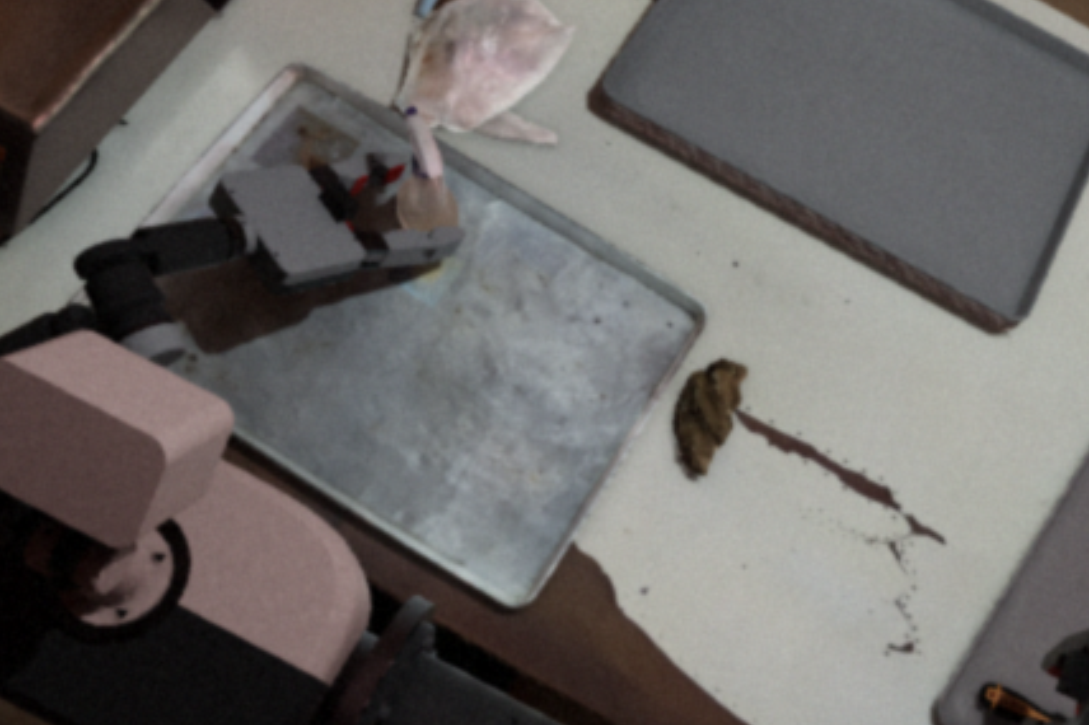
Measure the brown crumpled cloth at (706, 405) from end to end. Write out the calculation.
Physical size ~ 15.1 cm
Endpoints: (686, 467), (722, 359)
Size in the image = sqrt((722 - 686)**2 + (467 - 359)**2) = 114 px
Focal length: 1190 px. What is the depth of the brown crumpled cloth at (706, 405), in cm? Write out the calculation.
Depth = focal length * physical size / size in the image = 1190 * 15.1 / 114 = 157.6 cm
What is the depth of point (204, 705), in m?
0.74
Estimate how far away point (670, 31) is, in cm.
166.6
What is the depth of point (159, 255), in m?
1.16
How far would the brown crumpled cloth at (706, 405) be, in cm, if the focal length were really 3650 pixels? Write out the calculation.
Depth = focal length * physical size / size in the image = 3650 * 15.1 / 114 = 483.5 cm
